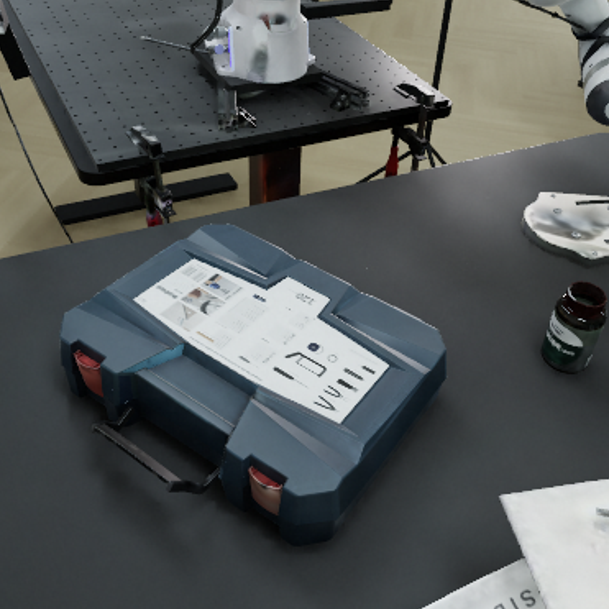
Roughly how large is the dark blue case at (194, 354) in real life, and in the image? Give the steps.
Physical size ≈ 38.6 cm
Edge pixels: (87, 300), (393, 456)
Size in pixels = sqrt((393 - 87)^2 + (456 - 300)^2) = 343 px
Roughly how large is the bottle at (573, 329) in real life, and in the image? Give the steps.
Physical size ≈ 12.1 cm
Edge pixels: (559, 372), (590, 284)
Size in pixels = sqrt((590 - 559)^2 + (372 - 284)^2) = 93 px
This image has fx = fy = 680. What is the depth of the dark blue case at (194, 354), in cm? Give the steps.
Depth = focal length * physical size / size in pixels = 680 * 38.6 / 343 = 76.5 cm
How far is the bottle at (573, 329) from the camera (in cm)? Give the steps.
Depth = focal length * physical size / size in pixels = 680 * 12.1 / 93 = 88.5 cm
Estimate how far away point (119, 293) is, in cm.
78.1
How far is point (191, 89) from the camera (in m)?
1.219
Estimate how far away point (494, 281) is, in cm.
101.9
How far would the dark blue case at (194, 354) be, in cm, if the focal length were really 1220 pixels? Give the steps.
Depth = focal length * physical size / size in pixels = 1220 * 38.6 / 343 = 137.3 cm
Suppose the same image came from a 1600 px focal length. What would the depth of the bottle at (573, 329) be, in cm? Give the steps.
Depth = focal length * physical size / size in pixels = 1600 * 12.1 / 93 = 208.2 cm
